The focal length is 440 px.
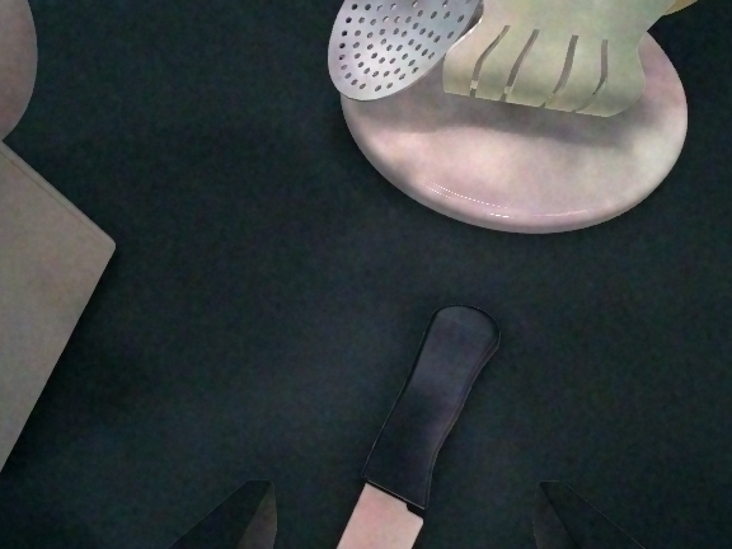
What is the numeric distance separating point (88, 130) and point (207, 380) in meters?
0.110

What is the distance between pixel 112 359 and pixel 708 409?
0.175 m

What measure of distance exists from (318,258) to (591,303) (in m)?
0.090

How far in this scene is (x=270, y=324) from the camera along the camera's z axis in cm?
13.6

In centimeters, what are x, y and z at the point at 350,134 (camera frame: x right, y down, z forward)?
(-0.6, -5.4, 16.8)

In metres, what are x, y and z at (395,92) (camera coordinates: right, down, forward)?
(0.009, -0.053, 0.127)

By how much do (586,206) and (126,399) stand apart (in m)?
0.153

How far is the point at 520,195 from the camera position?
0.469ft

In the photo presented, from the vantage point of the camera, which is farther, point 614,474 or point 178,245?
point 178,245

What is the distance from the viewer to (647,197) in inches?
6.00

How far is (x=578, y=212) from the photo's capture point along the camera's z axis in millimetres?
140

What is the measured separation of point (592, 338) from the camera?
131 mm

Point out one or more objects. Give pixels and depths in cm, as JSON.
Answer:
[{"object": "toy slotted turner", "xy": [628, 76], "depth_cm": 10.7}, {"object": "toy skimmer", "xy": [428, 8], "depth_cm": 13.3}, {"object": "toy kitchen knife", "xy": [454, 351], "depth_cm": 12.0}]

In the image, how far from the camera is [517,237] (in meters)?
0.147

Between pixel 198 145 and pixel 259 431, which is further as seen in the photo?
pixel 198 145

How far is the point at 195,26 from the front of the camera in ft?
0.642

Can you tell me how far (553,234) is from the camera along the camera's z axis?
0.147m
